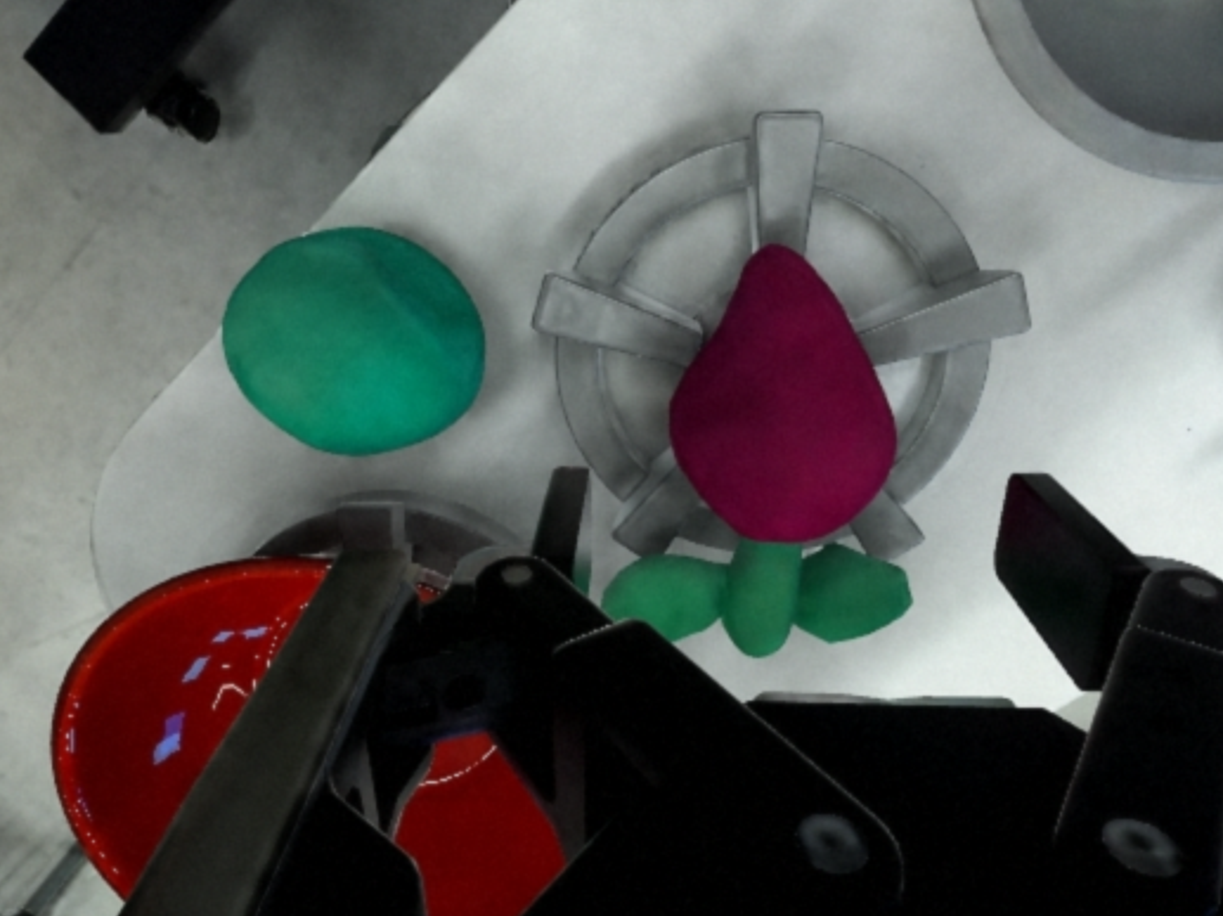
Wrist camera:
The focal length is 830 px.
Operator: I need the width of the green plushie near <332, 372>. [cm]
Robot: 6.7 centimetres
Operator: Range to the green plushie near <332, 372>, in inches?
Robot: 8.3 inches
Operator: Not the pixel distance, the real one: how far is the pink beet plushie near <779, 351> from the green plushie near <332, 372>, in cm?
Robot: 11.2 centimetres
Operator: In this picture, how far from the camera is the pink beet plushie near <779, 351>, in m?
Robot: 0.200 metres
